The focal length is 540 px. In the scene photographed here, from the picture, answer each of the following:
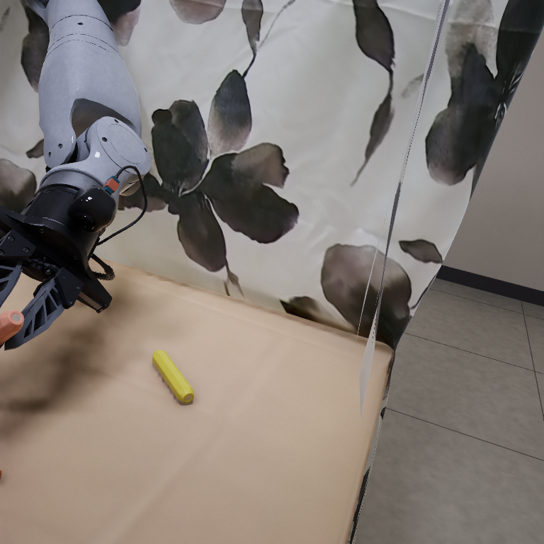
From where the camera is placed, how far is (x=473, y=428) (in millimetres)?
1832

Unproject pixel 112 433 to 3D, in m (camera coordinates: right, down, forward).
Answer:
(-0.148, 0.149, 0.503)

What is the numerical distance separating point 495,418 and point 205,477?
1.69 m

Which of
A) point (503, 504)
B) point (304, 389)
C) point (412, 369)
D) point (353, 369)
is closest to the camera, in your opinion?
point (304, 389)

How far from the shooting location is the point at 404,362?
216.3 centimetres

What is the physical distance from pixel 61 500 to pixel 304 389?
0.912 ft

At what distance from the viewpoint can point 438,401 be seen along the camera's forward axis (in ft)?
6.38

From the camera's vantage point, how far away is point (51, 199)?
515 millimetres

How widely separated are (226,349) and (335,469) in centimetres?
21.6

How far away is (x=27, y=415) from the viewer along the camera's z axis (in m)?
0.51

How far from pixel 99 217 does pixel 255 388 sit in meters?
0.25

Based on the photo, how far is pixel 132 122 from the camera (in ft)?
2.15

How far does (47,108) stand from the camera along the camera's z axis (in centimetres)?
60.9

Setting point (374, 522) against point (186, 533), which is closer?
point (186, 533)

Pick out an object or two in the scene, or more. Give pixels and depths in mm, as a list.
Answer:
- yellow straight stick (158, 356): 601 mm

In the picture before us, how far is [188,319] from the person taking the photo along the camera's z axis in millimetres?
716

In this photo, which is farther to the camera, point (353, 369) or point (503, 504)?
point (503, 504)

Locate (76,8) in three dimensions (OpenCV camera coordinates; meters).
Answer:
(-0.239, -0.321, 0.664)
